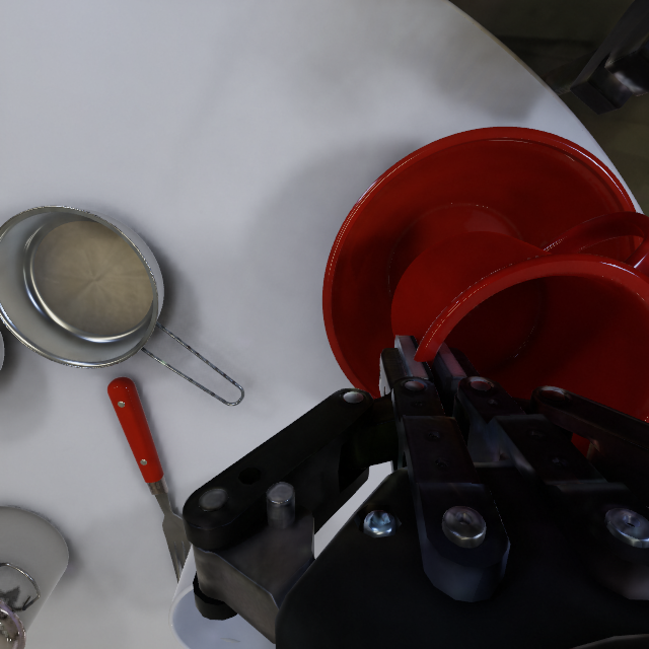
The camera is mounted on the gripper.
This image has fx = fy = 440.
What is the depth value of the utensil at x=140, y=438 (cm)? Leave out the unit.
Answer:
30.9
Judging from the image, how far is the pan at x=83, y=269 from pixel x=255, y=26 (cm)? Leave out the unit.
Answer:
17.4
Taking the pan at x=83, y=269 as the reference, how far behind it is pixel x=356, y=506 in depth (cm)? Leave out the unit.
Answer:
7.3
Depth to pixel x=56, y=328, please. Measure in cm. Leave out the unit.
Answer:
28.7
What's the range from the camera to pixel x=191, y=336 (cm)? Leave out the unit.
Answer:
29.4
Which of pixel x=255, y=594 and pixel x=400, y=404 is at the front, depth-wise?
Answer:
pixel x=255, y=594
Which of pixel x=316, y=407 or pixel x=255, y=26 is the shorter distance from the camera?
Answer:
pixel x=316, y=407
